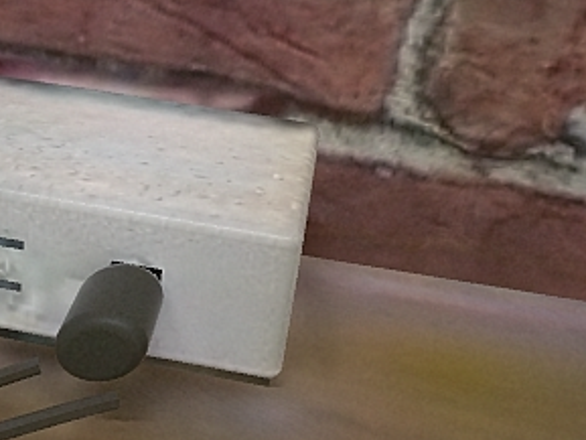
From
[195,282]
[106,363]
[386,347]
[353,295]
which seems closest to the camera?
[106,363]

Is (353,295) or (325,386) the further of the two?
(353,295)

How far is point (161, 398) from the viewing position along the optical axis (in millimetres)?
226

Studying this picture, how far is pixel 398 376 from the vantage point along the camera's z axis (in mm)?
248

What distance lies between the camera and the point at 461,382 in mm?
250

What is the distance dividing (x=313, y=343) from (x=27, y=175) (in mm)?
92

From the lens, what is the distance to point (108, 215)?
0.702 feet

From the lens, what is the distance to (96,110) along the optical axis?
0.853 ft

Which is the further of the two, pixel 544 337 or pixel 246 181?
pixel 544 337

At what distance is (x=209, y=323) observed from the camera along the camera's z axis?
22.6 centimetres

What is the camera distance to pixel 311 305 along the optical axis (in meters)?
0.271

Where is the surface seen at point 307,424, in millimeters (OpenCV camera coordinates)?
(3, 50, 227)

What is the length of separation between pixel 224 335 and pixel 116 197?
4.4 centimetres

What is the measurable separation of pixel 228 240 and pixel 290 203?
21mm

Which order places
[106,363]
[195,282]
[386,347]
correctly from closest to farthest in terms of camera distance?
[106,363]
[195,282]
[386,347]

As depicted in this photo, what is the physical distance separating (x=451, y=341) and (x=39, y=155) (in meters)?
0.127

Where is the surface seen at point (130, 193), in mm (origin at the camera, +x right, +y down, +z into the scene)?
(-40, -6, 219)

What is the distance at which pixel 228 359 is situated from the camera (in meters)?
0.231

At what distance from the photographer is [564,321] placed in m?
0.282

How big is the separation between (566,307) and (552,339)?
20 millimetres

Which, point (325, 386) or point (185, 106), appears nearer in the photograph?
point (325, 386)

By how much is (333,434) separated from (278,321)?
0.100ft

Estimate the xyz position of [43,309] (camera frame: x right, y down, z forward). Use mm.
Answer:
(-64, 23, 229)
